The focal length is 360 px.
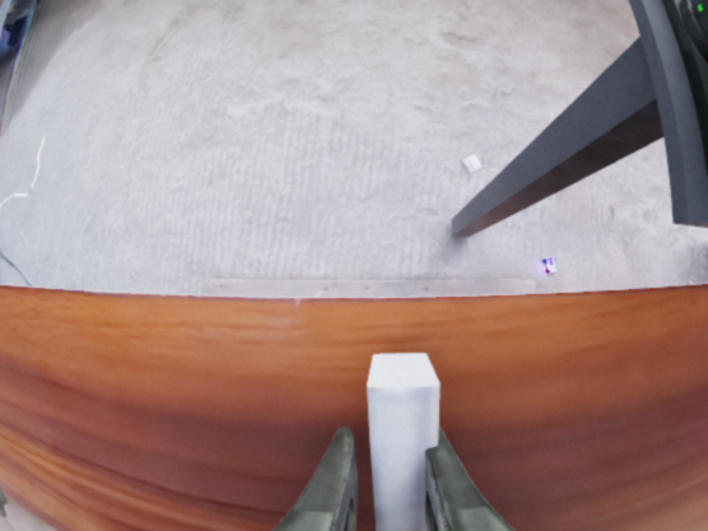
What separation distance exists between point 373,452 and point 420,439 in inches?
0.46

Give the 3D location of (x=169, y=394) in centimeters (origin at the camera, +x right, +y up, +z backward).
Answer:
(-7.8, -5.3, -13.2)

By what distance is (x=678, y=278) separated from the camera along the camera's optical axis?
0.905 meters

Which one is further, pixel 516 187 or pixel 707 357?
pixel 516 187

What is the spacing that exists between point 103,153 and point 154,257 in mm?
509

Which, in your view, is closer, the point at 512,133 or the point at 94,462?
the point at 94,462

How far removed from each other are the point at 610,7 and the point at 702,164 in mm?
1566

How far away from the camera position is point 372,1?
104.2 cm

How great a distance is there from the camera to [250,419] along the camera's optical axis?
0.421ft

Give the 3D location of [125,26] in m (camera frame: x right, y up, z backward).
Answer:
(-1.075, 1.048, -1.162)

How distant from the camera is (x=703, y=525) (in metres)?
0.102

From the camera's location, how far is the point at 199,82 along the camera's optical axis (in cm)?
109.6

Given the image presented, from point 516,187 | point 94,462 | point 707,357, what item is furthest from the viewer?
point 516,187

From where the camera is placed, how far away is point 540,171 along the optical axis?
35.5 centimetres

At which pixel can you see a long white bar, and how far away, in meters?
(395,404), 0.076 meters

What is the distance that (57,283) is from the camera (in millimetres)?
1149

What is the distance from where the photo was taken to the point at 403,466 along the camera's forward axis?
0.078 m

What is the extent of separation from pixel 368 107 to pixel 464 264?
1.810 feet
